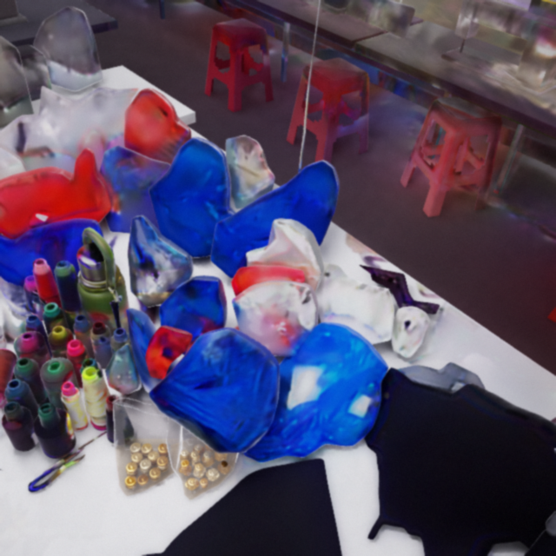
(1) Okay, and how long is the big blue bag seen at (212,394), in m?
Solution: around 0.313 m
